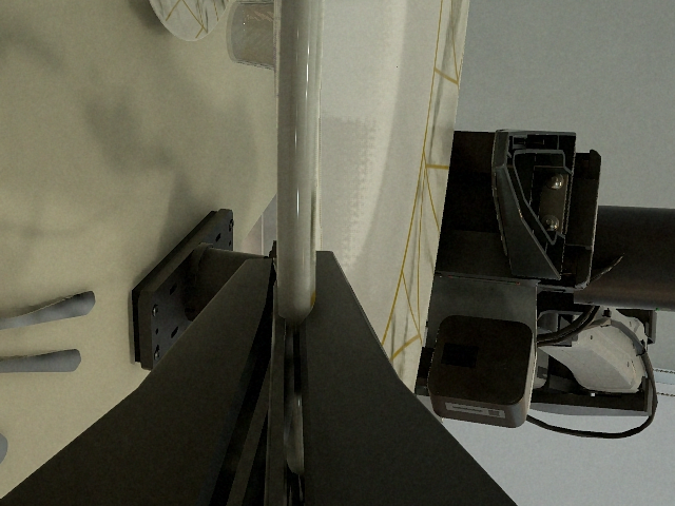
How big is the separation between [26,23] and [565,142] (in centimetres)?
28.2

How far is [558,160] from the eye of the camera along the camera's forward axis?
1.107ft

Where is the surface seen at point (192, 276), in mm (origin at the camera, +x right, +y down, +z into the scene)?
(-120, 20, 647)

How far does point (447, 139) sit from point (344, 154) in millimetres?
128

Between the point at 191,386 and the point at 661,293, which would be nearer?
the point at 191,386

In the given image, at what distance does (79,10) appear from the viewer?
46.2 centimetres

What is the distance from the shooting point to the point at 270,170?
37.68 inches

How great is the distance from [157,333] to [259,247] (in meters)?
0.652

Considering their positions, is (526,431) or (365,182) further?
(526,431)

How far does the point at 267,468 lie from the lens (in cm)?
4.8

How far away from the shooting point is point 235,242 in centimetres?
85.0

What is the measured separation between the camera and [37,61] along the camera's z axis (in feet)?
1.395

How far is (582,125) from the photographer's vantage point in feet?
3.132

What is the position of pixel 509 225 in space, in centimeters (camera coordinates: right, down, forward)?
(6.9, -1.1, 31.2)

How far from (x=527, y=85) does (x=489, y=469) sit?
2.101 ft

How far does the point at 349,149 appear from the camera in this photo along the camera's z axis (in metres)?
0.177

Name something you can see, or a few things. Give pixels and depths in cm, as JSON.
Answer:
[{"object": "silver utensil", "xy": [51, 364], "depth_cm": 47.7}]

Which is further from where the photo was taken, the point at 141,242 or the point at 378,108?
the point at 141,242
